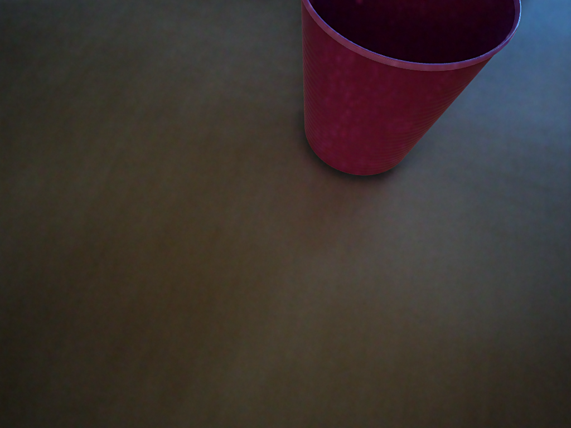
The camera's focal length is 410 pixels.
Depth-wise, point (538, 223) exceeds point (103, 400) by 5cm.
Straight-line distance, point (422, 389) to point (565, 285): 8cm.
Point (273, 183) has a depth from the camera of 20cm.
